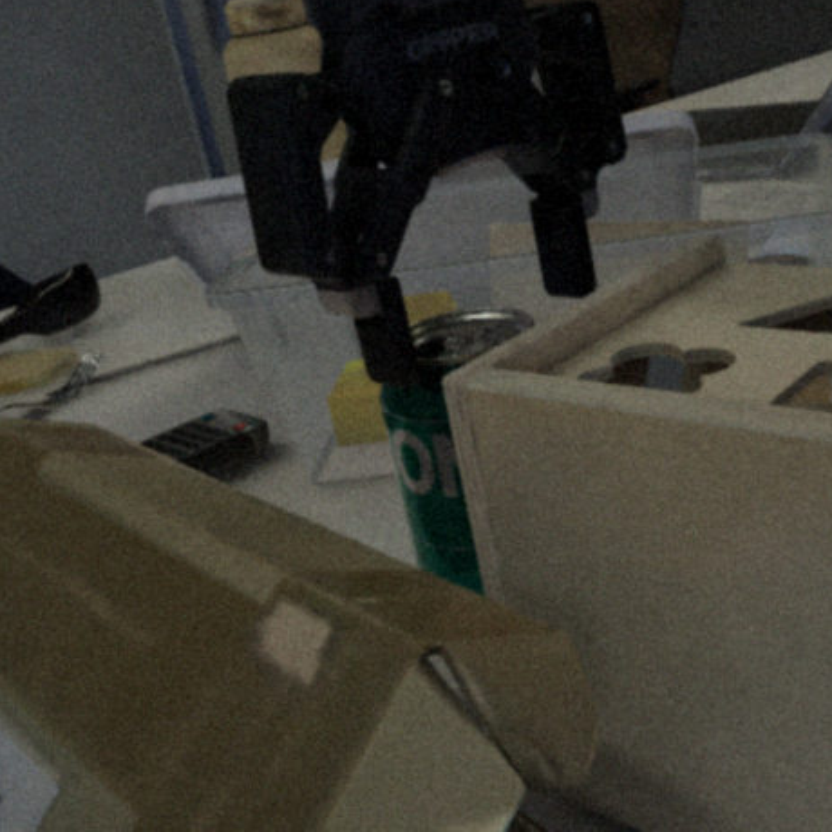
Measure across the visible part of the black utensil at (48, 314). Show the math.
Actual size ≈ 4.2 cm
Edge pixels: (34, 284), (57, 332)
Size in the image = sqrt((57 - 34)^2 + (332 - 284)^2) = 53 px
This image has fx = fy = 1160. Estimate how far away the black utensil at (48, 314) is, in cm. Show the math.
Distance from the camera = focal length * actual size / size in the image = 1160 * 4.2 / 53 = 91.9 cm
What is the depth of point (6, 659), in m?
0.32
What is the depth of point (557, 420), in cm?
29.8
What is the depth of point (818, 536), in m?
0.26
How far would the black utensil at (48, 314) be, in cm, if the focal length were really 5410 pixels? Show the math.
Distance from the camera = focal length * actual size / size in the image = 5410 * 4.2 / 53 = 428.7 cm
